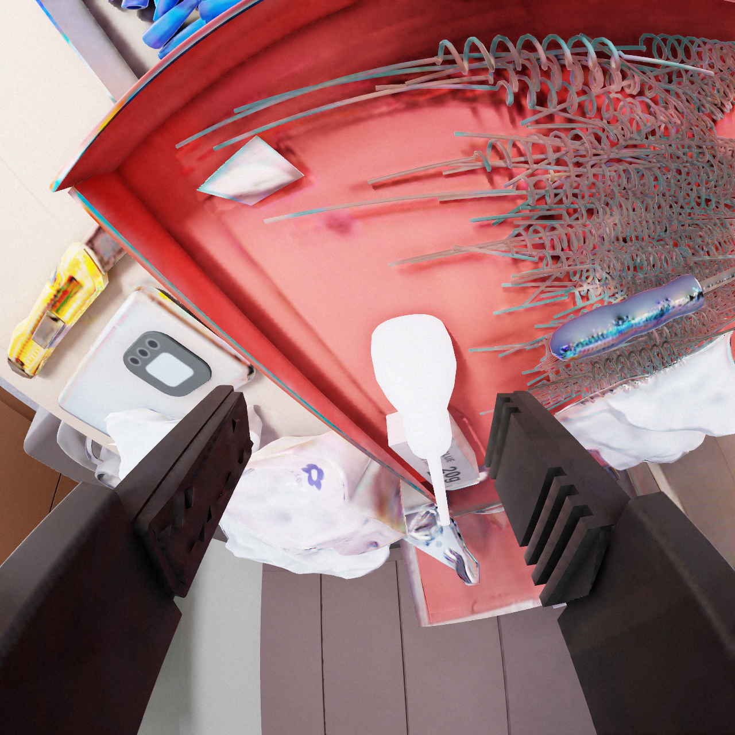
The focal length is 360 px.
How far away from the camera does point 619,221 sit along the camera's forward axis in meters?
0.12

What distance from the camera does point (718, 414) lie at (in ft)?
0.49

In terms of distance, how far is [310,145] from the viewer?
0.10 metres

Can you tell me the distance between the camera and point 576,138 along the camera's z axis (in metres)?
0.10

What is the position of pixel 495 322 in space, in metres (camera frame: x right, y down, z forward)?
(0.064, -0.023, 0.172)

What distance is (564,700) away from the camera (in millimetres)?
921

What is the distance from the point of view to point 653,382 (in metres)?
0.21

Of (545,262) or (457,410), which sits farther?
(457,410)

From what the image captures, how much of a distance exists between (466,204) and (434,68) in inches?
2.13

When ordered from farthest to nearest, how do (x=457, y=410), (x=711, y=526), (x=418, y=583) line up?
(x=418, y=583)
(x=711, y=526)
(x=457, y=410)

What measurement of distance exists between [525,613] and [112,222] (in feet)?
6.09

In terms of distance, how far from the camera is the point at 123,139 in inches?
2.97

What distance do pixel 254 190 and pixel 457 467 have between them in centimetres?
21.9

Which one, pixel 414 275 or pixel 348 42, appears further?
pixel 414 275

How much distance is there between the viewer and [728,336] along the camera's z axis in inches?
6.23

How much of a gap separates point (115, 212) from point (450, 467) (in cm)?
24.5

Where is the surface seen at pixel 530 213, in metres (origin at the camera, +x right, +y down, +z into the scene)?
(0.062, -0.059, 0.119)

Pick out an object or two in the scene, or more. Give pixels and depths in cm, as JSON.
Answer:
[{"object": "coiled metal wire", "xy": [592, 58], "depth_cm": 5.9}, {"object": "yellow utility knife", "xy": [37, 343], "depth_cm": 14.6}, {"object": "white glue bottle", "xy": [398, 344], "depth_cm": 15.3}, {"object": "blue-handled screwdriver", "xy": [622, 318], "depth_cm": 13.4}]
